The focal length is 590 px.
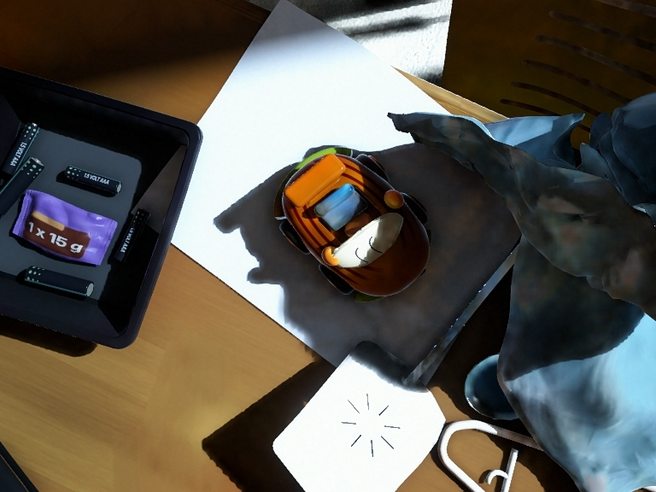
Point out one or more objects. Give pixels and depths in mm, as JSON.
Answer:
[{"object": "slotted rectangular slab", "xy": [319, 432], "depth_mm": 416}, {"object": "sweet", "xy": [92, 237], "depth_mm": 460}, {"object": "battery", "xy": [16, 161], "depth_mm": 467}, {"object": "orange toy car", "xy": [359, 220], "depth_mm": 424}, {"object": "white clothes hanger", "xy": [446, 432], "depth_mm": 453}]

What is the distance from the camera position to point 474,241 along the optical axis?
46.8cm

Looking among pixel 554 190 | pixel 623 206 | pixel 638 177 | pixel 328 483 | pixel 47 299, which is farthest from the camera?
pixel 47 299

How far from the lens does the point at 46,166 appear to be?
477 millimetres

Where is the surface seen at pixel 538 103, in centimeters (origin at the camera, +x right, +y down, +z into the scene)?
(25.4, -17.1, 71.5)

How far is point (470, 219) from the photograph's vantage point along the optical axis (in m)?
0.469

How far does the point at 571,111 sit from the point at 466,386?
1.346ft

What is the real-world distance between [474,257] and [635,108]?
0.502 feet

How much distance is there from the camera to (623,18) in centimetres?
55.4

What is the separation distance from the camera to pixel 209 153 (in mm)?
476

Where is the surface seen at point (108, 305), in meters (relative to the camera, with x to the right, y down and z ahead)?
(-0.172, 0.047, 0.467)

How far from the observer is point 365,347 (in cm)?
45.0

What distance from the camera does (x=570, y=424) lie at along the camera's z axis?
16.47 inches

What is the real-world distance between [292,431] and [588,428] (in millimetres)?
205

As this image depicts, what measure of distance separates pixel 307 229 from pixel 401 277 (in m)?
0.075

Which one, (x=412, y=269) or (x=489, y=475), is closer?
(x=412, y=269)

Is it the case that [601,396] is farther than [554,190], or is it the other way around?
[601,396]

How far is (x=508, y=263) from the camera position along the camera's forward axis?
1.502 feet
